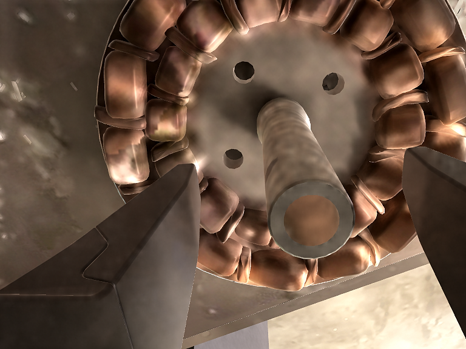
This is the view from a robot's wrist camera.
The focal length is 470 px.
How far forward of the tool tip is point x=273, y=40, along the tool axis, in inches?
2.8 in from the fingertips.
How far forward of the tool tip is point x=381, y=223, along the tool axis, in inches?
2.0 in from the fingertips.
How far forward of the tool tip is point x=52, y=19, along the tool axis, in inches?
4.2 in from the fingertips.
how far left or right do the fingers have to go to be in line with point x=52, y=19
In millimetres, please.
Maybe 93 mm to the left.
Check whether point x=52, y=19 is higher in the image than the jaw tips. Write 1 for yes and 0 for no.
1.
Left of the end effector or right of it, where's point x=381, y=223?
I'd say right.
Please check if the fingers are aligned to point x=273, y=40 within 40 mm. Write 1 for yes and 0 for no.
1
